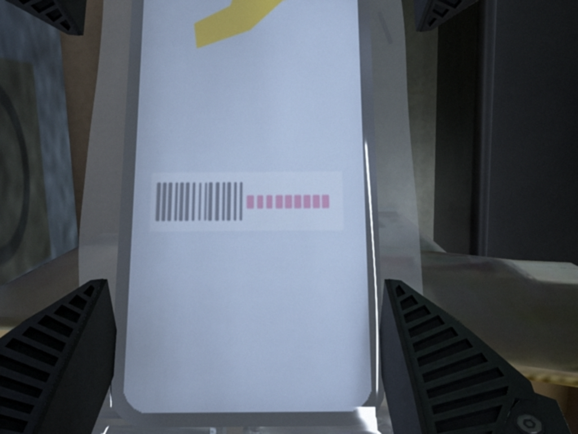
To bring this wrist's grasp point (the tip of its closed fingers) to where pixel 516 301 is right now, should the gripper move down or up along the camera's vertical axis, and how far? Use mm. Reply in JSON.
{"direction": "down", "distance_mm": 25}

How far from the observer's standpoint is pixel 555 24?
0.752 meters

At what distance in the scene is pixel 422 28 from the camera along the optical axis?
0.170 meters

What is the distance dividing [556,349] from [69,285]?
24.3cm

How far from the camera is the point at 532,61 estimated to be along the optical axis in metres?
0.760

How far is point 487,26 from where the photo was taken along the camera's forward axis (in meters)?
0.754

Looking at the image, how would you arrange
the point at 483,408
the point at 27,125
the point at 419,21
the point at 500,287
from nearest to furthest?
1. the point at 483,408
2. the point at 419,21
3. the point at 500,287
4. the point at 27,125

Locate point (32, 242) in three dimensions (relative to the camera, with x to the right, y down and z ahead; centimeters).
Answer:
(-17.8, 1.8, 41.1)

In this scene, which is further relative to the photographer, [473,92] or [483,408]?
[473,92]

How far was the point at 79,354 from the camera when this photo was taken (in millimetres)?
137

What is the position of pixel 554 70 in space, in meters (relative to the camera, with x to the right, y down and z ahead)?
(0.340, -0.188, 0.762)

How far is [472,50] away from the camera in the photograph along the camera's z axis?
785mm

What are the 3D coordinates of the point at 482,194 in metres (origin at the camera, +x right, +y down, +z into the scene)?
(0.257, -0.030, 0.791)

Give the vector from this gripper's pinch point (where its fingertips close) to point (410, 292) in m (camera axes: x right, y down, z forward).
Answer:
(0.042, -0.004, -0.020)

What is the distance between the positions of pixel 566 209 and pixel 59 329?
778 millimetres

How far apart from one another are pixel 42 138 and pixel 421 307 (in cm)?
36.6

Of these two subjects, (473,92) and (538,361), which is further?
(473,92)

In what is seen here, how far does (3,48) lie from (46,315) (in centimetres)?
29.1

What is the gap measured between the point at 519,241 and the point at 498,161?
0.369 ft

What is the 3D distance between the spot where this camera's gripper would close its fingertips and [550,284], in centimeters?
28.3

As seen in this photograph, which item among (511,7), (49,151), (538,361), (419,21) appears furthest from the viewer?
(511,7)

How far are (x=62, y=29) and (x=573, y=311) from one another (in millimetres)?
299

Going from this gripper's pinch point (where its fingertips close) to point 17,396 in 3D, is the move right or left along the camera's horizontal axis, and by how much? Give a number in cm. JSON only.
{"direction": "left", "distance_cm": 4.5}

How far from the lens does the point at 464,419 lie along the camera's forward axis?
0.392 ft

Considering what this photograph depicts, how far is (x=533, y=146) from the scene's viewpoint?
778 millimetres

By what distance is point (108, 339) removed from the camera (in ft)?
0.521

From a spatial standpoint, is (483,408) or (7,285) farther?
(7,285)
